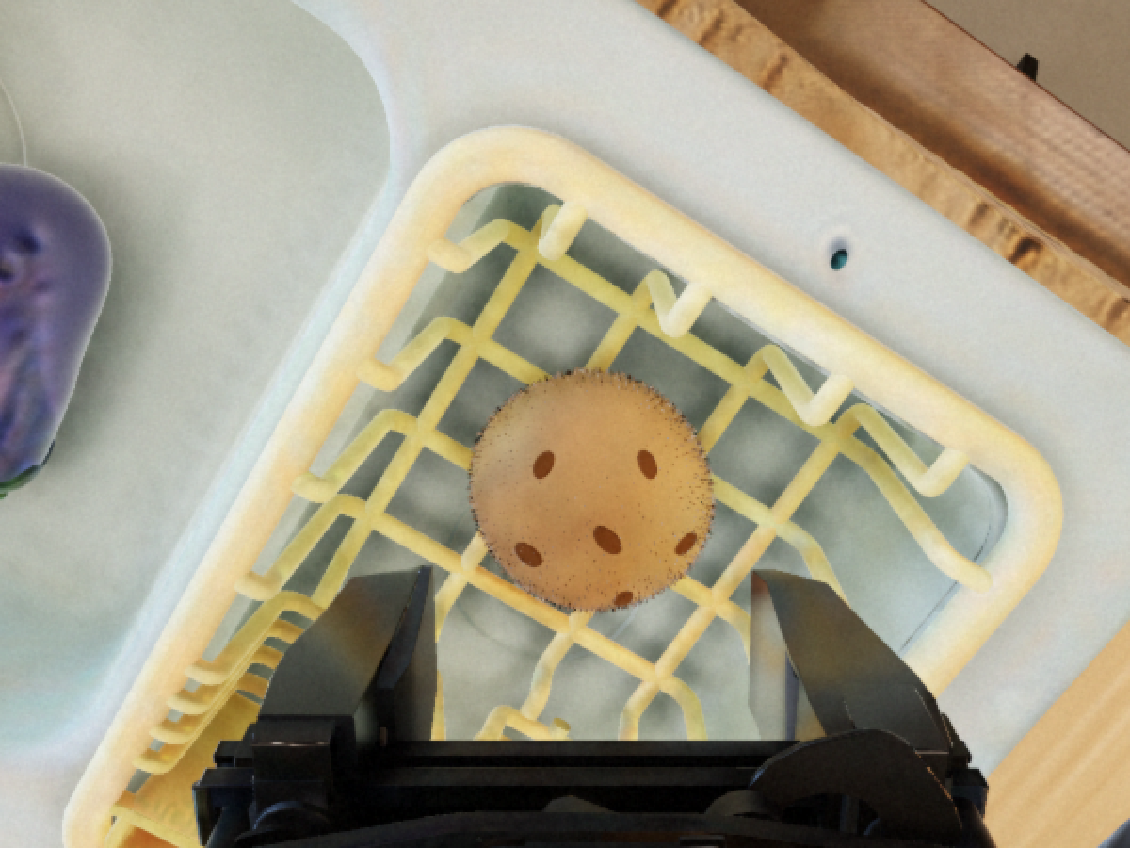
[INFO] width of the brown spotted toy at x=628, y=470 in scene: 2.0 inches
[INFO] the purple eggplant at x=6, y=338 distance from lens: 8.8 inches
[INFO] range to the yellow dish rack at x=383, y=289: 7.4 inches
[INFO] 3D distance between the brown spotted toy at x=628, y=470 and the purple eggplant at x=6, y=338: 4.9 inches
